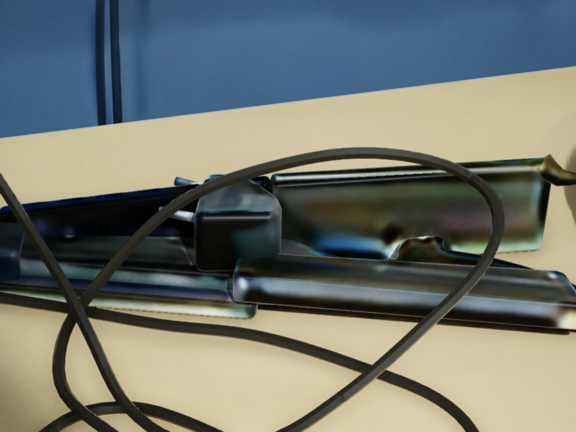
Prompt: Estimate depth: the point at column 575, row 43.
Response: Depth: 98.2 centimetres.

Prompt: distance from camera to the long black cable at column 121, row 406?
Response: Around 71.4 centimetres.

Prompt: Give the depth of the point at column 61, row 115 relative to the camera.
Response: I'd say 93.7 centimetres.

Prompt: Straight-line distance, the point at column 149, row 352 to the long black cable at column 121, row 406?
Response: They're about 3.8 centimetres apart.

Prompt: The point at column 149, row 352 — depth?
Response: 74.6 centimetres, roughly.

